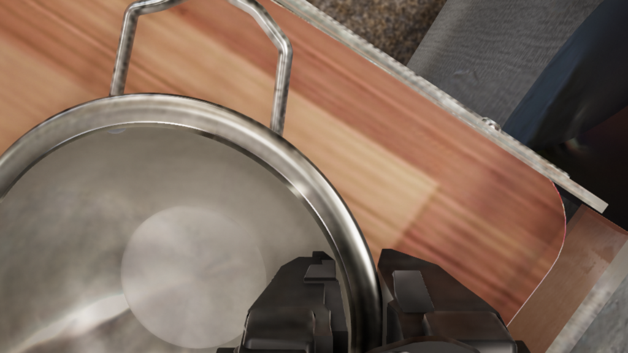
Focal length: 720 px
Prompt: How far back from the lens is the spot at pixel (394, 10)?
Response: 27.5 in.

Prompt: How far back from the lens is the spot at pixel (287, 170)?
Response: 5.7 in.

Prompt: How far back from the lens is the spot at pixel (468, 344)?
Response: 4.4 in.

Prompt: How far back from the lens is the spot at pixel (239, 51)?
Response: 7.5 in.

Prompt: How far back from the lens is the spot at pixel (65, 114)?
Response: 5.9 in.

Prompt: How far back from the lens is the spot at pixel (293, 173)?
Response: 5.7 in.

